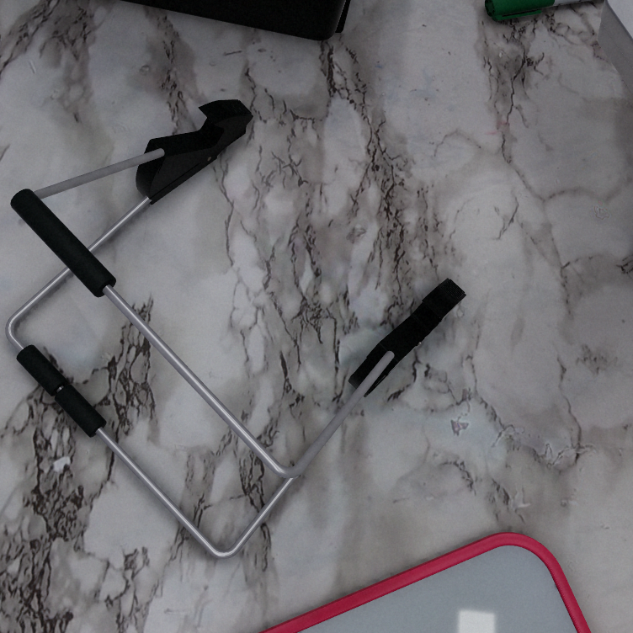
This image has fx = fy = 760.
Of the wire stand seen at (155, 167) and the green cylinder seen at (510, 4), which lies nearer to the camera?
The closer one is the wire stand.
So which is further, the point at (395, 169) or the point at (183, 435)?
I'd go with the point at (395, 169).
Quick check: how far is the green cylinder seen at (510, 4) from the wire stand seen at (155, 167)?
I get 0.244 metres.
